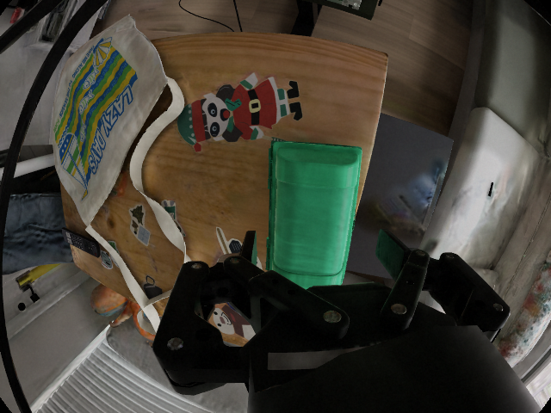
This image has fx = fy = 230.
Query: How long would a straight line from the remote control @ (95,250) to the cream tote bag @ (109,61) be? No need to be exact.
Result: 36 cm
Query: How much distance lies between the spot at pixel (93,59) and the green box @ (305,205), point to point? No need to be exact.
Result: 44 cm
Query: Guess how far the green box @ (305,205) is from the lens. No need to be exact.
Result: 17 cm
